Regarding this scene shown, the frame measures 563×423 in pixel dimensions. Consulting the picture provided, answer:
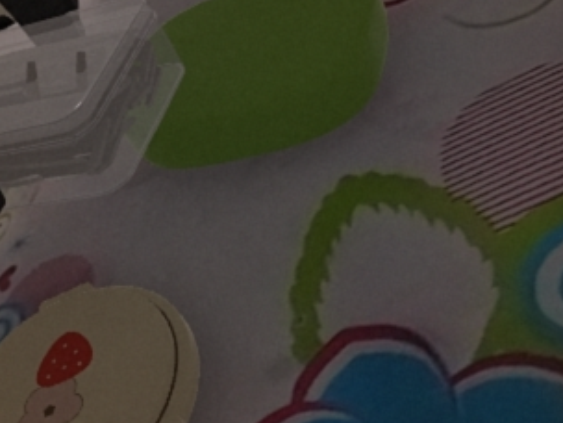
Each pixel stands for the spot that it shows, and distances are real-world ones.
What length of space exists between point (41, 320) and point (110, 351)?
1.31 inches

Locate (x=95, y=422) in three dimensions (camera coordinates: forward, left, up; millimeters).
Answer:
(245, 47, -53)

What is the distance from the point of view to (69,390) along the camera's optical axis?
257mm

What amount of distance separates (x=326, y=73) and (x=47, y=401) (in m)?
0.12

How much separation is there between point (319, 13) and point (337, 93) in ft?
0.12

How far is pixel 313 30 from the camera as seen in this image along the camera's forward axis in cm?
30.5

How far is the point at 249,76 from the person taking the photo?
0.30m

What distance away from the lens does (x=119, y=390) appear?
0.25 metres

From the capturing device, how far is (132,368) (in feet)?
0.83

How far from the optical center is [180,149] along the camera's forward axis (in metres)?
0.31

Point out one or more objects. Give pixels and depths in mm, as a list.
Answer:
- cream cartoon compact [54, 409]: 254 mm

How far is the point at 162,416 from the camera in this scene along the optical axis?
0.24 metres

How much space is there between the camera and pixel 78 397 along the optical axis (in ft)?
0.83

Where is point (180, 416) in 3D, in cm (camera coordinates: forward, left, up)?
(24.1, 2.5, -5.1)

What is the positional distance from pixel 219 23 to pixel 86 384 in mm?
140
